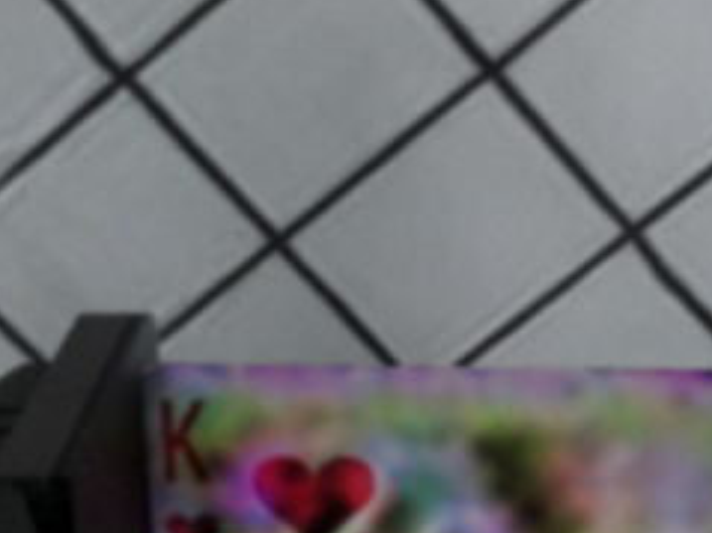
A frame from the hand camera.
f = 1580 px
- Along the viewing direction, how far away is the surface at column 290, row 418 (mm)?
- 149 mm.
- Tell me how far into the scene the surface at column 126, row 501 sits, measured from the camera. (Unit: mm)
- I'd say 141 mm.
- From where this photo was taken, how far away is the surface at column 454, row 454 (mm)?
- Maybe 150 mm.
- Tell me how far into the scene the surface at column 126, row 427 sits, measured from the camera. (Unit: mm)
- Roughly 141 mm.
